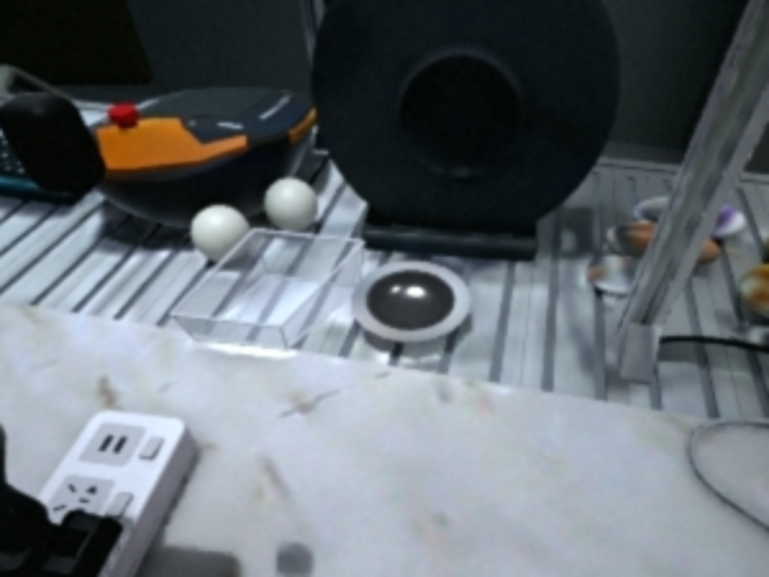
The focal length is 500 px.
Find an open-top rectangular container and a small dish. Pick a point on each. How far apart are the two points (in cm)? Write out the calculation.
Open-top rectangular container: at (262, 278), depth ~ 50.8 cm
Small dish: at (378, 301), depth ~ 48.0 cm
Difference in the image plane ~ 12.3 cm
Depth difference = 50.8 - 48.0 = 2.8 cm
Straight-line distance = sqrt(difference in the image plane**2 + depth difference**2) = sqrt(12.3**2 + 2.8**2) = 12.6 cm
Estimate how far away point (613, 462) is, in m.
0.379
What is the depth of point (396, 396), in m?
0.418
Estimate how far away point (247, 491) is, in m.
0.361
